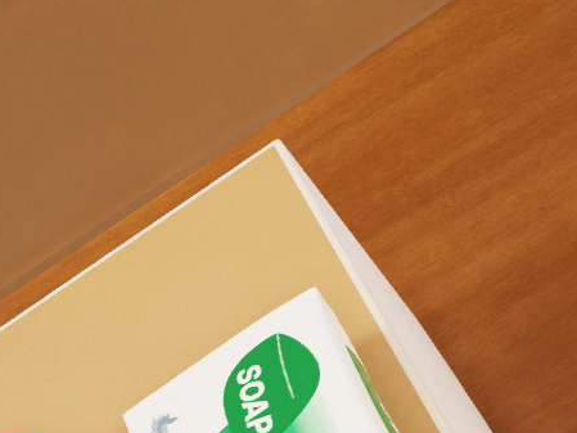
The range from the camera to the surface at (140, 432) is 25.6 centimeters.
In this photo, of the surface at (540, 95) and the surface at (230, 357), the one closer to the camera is the surface at (230, 357).
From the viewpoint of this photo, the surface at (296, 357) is 24.5 centimeters away.
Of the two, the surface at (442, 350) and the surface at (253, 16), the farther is the surface at (253, 16).
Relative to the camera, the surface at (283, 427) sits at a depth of 23.4 centimeters.
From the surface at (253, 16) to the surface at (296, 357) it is 26.3 centimeters.
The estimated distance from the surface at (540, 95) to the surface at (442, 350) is 11.6 centimeters.
